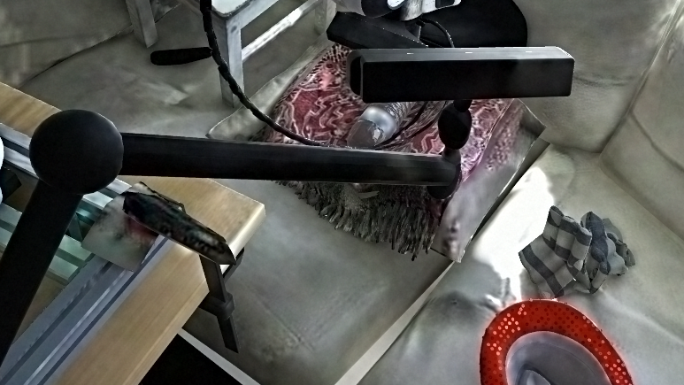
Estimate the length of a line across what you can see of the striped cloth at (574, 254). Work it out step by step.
Real size ~ 14.9 cm
Endpoints: (548, 211), (596, 291)
Size in pixels = sqrt((596 - 548)**2 + (291 - 211)**2) = 93 px
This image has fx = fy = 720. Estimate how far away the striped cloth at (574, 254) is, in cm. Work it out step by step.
Depth = focal length * real size / size in pixels = 720 * 14.9 / 93 = 115.4 cm
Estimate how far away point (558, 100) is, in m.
1.31
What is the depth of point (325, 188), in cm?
116.6
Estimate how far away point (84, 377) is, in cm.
66.0
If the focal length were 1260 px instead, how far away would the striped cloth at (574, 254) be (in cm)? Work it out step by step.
Depth = focal length * real size / size in pixels = 1260 * 14.9 / 93 = 201.9 cm
